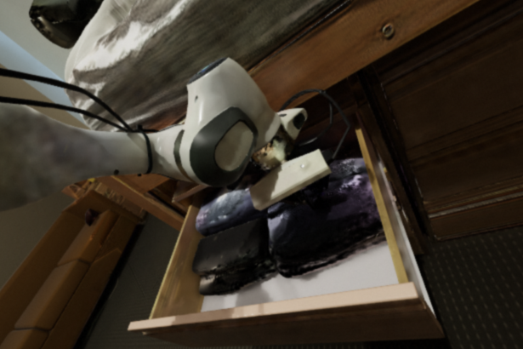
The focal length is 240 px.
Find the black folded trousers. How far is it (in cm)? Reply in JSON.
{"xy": [230, 248], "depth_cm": 67.2}
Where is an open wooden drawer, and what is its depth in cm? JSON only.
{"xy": [308, 309], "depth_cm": 33.7}
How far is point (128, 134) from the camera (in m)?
0.354
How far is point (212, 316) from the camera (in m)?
0.435
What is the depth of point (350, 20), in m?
0.381
